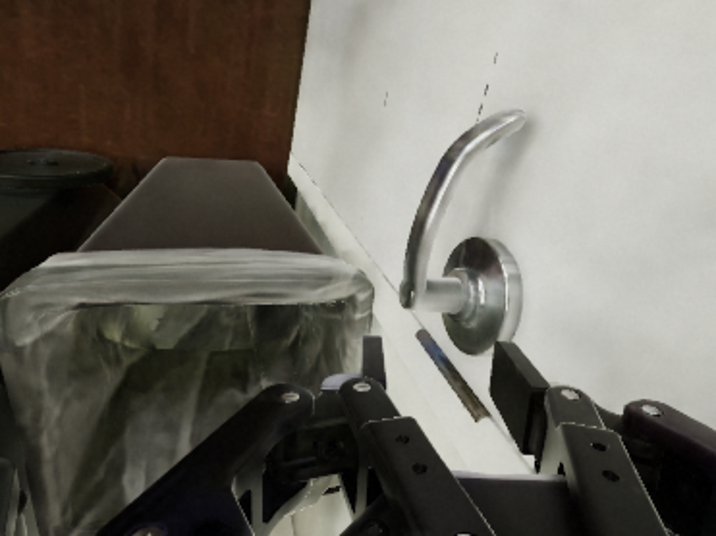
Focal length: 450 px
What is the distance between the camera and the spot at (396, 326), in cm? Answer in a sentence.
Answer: It's 47.7 centimetres away.
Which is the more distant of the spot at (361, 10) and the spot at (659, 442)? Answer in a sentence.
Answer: The spot at (361, 10) is more distant.
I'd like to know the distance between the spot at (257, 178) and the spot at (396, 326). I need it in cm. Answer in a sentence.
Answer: I get 59.9 centimetres.
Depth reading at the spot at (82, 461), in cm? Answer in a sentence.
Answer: The spot at (82, 461) sits about 56.7 centimetres away.
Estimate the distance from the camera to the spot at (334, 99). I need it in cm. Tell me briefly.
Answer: Approximately 76.2 centimetres.
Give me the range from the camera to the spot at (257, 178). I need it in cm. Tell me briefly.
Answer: Roughly 95.7 centimetres.
